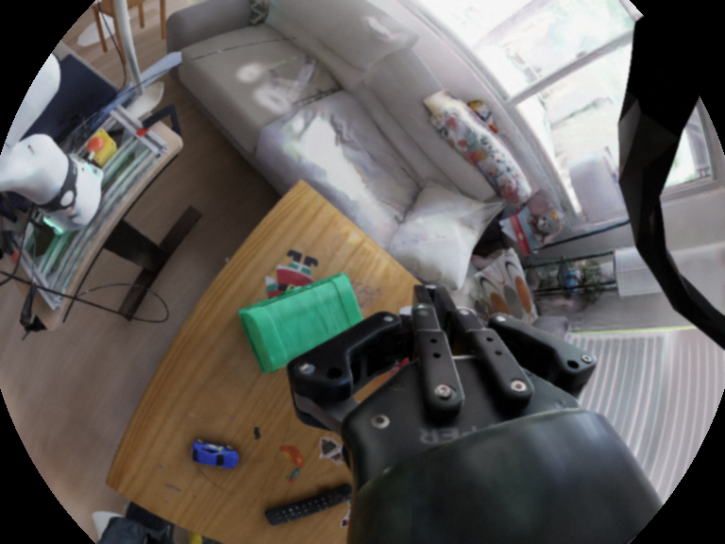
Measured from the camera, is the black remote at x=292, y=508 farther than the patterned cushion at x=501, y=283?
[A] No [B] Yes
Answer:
[A] No
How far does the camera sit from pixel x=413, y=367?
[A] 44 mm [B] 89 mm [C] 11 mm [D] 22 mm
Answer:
[B] 89 mm
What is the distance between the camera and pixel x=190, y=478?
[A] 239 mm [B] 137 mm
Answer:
[A] 239 mm
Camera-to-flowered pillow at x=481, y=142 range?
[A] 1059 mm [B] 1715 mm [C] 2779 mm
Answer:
[A] 1059 mm
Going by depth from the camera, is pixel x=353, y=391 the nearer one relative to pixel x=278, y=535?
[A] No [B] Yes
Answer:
[B] Yes
